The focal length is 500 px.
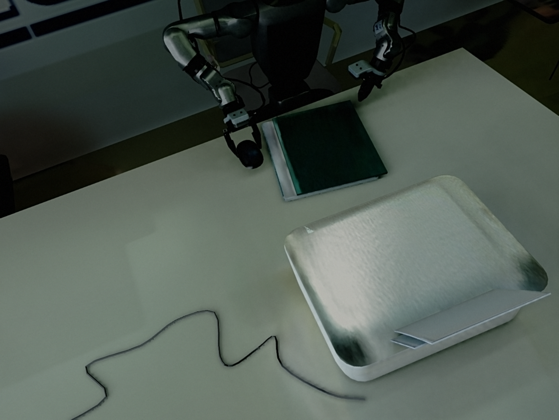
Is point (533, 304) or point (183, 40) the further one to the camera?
point (183, 40)

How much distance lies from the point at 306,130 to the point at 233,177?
0.265 metres

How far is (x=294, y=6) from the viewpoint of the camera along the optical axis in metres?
1.383

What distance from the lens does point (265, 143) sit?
152.5cm

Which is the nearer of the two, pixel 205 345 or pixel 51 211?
pixel 205 345

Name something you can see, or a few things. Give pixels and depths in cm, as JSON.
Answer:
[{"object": "black rounded oval block", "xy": [248, 158], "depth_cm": 140.2}, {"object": "white printer", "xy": [412, 295], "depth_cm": 95.1}, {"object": "dark green rectangular slab", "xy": [306, 141], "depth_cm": 147.6}, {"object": "black power cord", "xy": [316, 387], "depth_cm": 100.8}]

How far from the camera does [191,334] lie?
1130 mm

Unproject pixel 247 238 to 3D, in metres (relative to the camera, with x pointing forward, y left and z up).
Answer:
(1.291, 0.082, -0.073)

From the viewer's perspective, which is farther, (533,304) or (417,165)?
(417,165)

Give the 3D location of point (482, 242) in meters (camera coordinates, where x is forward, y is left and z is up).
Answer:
(1.009, -0.408, -0.065)

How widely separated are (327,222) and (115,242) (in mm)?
597

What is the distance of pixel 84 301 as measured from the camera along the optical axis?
4.023ft

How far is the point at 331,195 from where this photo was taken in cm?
135.1

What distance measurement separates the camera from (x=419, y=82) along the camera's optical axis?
1.626 meters

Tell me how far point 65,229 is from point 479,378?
1100 millimetres

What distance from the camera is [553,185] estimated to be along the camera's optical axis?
1.277 m

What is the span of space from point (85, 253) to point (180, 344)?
15.89 inches

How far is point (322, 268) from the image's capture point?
1.017m
